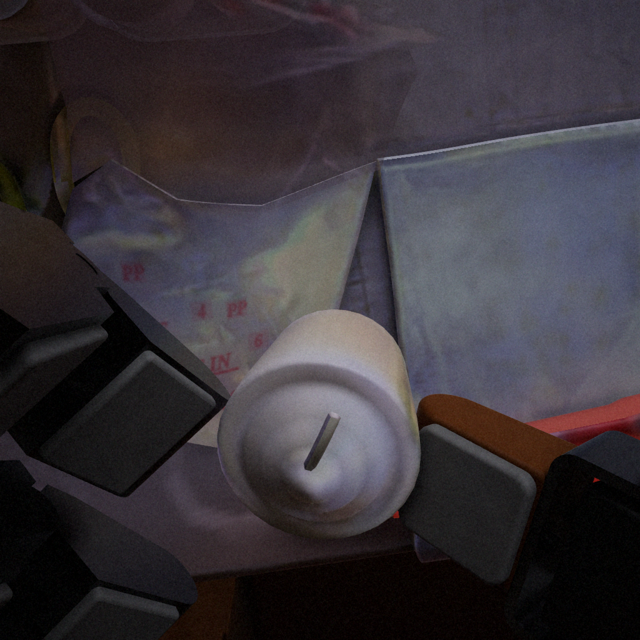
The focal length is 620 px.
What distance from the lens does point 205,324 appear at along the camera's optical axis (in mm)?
240

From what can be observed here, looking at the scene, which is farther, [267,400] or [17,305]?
[267,400]

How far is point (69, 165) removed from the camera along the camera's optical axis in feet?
0.764

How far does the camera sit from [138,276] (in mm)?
234

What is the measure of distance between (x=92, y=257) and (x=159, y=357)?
0.138m

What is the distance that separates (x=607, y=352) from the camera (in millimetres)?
261

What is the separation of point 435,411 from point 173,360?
51 millimetres

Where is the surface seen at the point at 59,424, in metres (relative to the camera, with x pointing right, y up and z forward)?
(-0.045, -0.018, 0.106)

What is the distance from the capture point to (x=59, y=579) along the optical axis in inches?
4.32

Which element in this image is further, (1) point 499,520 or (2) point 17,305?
(1) point 499,520

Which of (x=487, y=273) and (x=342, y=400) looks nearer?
(x=342, y=400)

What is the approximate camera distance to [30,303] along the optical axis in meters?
0.065

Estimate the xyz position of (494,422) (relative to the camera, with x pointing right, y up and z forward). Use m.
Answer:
(0.034, -0.020, 0.122)

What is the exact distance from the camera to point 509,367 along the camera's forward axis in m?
0.261

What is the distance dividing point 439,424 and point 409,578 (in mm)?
716

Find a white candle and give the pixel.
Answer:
[344,475]

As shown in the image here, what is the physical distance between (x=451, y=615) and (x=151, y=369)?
790mm

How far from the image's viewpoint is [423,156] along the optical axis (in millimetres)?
235
